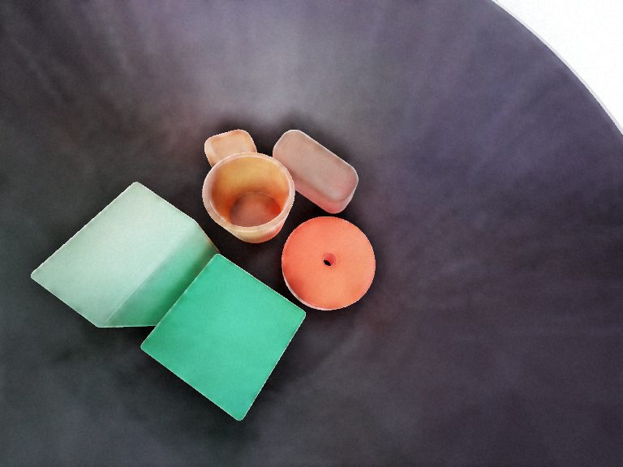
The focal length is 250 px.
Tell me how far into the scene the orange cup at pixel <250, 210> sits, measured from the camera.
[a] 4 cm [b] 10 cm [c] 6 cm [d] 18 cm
b
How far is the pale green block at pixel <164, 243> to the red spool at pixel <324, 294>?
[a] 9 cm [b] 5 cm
b
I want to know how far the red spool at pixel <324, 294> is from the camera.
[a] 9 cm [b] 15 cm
a
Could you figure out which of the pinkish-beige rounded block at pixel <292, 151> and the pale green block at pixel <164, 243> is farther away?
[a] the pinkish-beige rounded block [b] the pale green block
a
